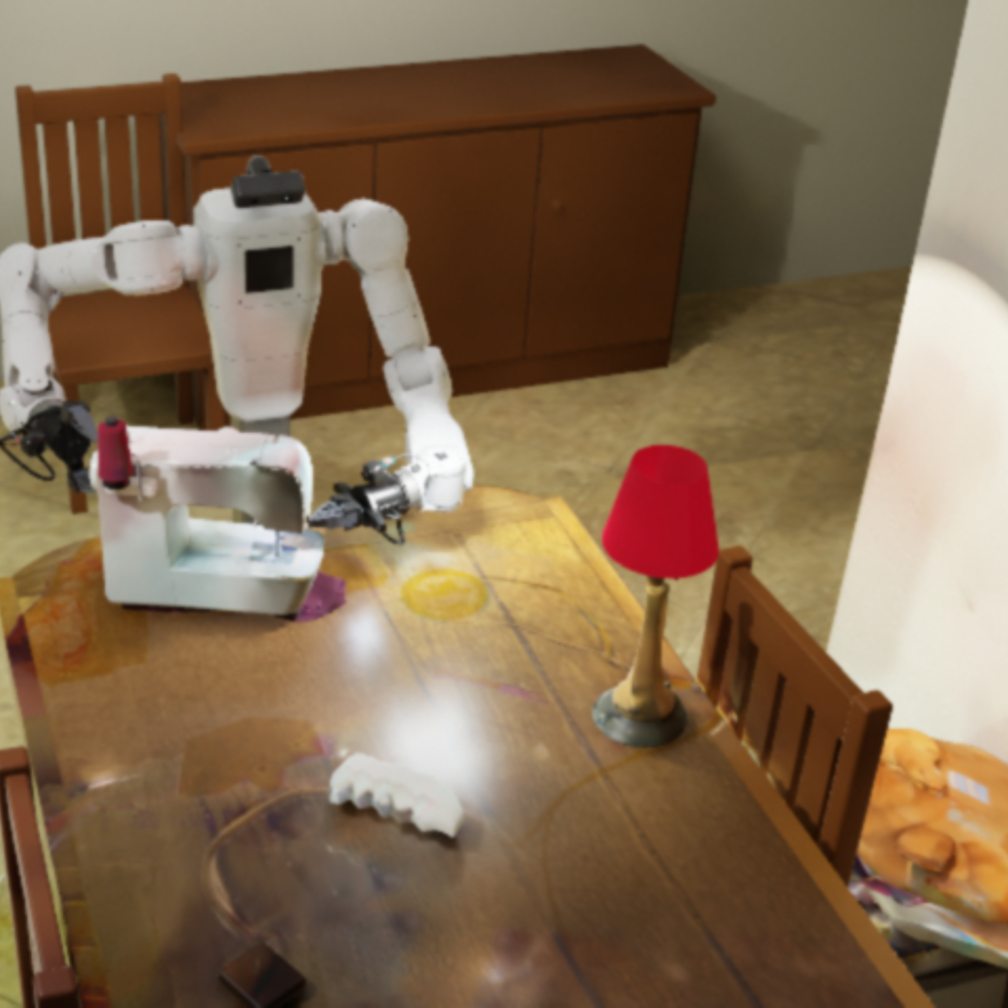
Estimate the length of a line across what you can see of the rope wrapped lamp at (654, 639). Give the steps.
Real span ≈ 47.5 cm
Edges: (648, 747), (666, 445)
Apparent span = √((666 − 648)² + (747 − 445)²) = 303 px
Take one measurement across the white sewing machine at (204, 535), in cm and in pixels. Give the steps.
Real span ≈ 30.0 cm
Edges: (199, 608), (212, 430)
Apparent span = √((212 − 199)² + (608 − 430)²) = 178 px
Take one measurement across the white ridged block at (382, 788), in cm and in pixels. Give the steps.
Real span ≈ 19.8 cm
Edges: (334, 773), (463, 813)
Apparent span = √((463 − 334)² + (813 − 773)²) = 135 px
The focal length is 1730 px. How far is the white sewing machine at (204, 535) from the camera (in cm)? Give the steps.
Depth = focal length × real span / apparent span = 1730 × 30.0 / 178 = 291.6 cm
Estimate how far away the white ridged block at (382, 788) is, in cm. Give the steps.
Depth = focal length × real span / apparent span = 1730 × 19.8 / 135 = 253.7 cm
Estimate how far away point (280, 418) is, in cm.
327.4
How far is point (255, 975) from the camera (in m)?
2.22
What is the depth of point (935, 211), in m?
3.00
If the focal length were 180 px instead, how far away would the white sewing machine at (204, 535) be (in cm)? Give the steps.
Depth = focal length × real span / apparent span = 180 × 30.0 / 178 = 30.3 cm
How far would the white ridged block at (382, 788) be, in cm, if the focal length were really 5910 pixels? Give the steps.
Depth = focal length × real span / apparent span = 5910 × 19.8 / 135 = 866.8 cm
